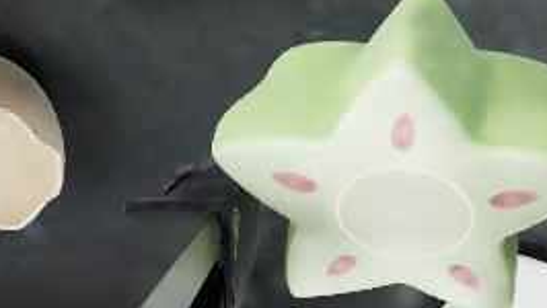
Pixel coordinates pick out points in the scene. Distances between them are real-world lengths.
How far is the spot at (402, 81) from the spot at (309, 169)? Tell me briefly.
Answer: About 0.8 inches, straight-line.
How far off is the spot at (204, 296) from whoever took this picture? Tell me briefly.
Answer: Estimated at 5.1 inches.
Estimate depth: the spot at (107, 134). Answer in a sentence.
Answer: The camera is 8.8 inches from the spot at (107, 134).
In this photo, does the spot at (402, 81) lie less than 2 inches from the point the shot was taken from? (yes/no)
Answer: No
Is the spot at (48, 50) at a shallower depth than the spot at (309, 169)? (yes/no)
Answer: No
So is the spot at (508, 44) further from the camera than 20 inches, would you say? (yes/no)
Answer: No
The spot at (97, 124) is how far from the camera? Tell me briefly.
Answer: Somewhere near 8.7 inches.
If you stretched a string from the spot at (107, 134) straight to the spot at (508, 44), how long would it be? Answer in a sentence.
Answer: It's about 3.8 inches.
